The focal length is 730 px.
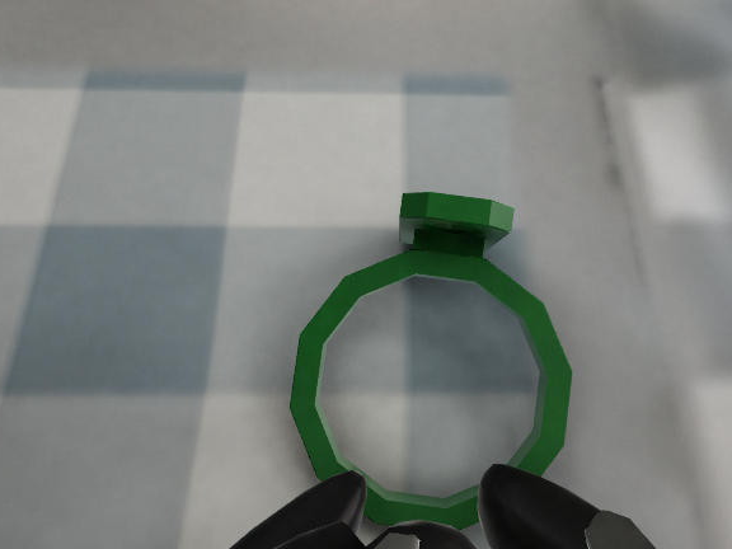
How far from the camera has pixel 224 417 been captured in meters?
0.195

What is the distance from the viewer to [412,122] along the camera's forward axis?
0.244 metres

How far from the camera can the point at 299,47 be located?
10.19 inches

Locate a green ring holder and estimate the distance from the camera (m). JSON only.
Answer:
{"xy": [455, 221], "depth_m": 0.161}

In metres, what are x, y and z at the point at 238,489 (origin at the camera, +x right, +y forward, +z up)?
(-0.032, 0.186, -0.055)

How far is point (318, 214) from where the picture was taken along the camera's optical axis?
0.226 metres

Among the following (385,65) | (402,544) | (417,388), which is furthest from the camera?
(385,65)

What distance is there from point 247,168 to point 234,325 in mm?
55

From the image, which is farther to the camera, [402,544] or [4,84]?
[4,84]

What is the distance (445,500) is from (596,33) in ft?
0.591

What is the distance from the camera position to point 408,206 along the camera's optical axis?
0.165 m

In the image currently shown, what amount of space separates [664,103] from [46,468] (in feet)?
0.735

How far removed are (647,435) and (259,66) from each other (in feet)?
0.567

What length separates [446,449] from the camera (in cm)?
19.2

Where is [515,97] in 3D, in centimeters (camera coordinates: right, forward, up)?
(5.2, 25.0, 6.1)

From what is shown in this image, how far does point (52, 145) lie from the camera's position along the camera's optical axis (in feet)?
0.776

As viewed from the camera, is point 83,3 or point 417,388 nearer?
point 417,388

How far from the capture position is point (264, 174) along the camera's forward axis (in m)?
0.233
